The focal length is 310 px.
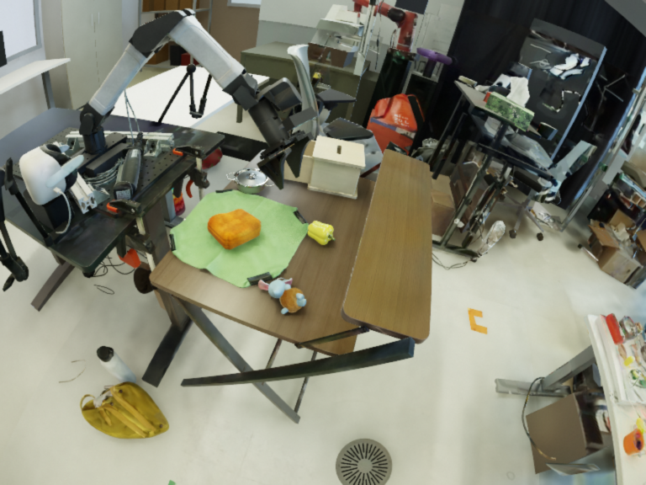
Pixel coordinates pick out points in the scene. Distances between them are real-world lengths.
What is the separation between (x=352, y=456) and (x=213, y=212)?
995 millimetres

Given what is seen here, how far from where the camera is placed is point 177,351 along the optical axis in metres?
1.140

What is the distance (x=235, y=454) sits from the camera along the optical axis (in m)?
0.907

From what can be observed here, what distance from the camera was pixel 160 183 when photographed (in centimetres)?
68.9

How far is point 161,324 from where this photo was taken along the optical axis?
1.208 m

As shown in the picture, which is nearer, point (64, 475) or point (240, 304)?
point (240, 304)

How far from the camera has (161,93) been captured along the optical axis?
1257mm

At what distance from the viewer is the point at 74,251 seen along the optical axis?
493mm

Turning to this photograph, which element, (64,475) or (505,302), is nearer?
(64,475)

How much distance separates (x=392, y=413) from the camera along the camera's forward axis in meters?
1.126

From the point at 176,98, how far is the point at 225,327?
1.068 metres

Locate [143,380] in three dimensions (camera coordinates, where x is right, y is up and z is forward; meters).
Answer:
(-0.716, -0.548, 1.004)

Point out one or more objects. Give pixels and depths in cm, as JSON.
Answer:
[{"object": "orange block", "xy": [245, 226], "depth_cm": 67.0}, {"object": "silver cookware", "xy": [254, 179], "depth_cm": 82.9}, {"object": "yellow bell pepper", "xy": [325, 234], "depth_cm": 71.6}, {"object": "black cylinder", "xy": [128, 167], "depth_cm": 62.2}]

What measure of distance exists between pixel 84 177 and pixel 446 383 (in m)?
1.578

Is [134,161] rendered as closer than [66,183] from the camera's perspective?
No

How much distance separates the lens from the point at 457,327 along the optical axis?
1495 mm

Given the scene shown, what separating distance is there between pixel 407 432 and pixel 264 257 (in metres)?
0.967

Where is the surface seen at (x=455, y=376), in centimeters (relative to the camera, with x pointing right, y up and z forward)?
(63.1, -63.9, 128.4)
